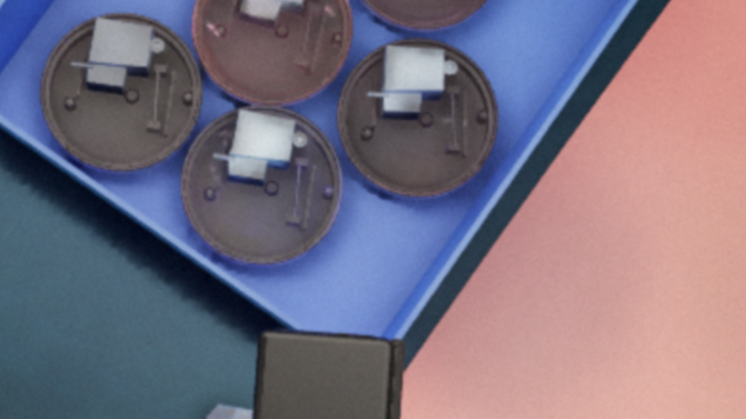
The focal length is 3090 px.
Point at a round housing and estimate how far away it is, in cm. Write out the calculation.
Pixel: (399, 128)
Endpoints: (335, 119), (497, 119)
Apparent size = 497 − 335 = 162 px
Actual size ≈ 6.5 cm
Distance = focal length × actual size ÷ apparent size = 3090 × 6.5 ÷ 162 = 124.0 cm
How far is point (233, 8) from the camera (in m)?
1.24
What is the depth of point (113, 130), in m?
1.23
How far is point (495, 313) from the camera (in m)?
1.24
